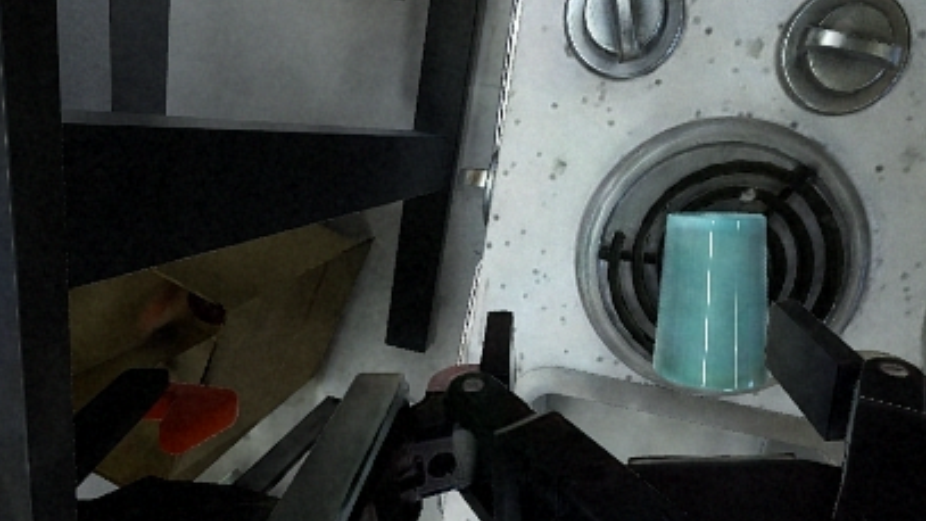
Looking at the wrist feed, should the fingers be moved up or down to point at the stove knob at <847, 30>? Answer in JSON. Answer: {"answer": "up"}
Looking at the wrist feed, should the fingers be moved up or down to point at the light teal cup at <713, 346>? Answer in JSON. Answer: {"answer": "down"}
Looking at the wrist feed, should the fingers be moved up or down to point at the spot at pixel <751, 169>? Answer in JSON. Answer: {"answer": "up"}
Looking at the wrist feed, should the fingers be moved up or down to point at the spot at pixel <208, 428>? Answer in JSON. Answer: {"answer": "down"}
how far in front of the tool tip is the stove knob at <847, 30>, along the approach
(Unit: centimeters) Answer in JSON. Answer: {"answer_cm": 9.6}
Left/right offset of the stove knob at <847, 30> with respect to the end effector in centimeters? Answer in JSON. Use signs: + is right. Answer: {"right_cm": 9.9}
Does the light teal cup lie on the left-hand or right-hand side of the gripper? Answer in JSON. Answer: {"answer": "right"}
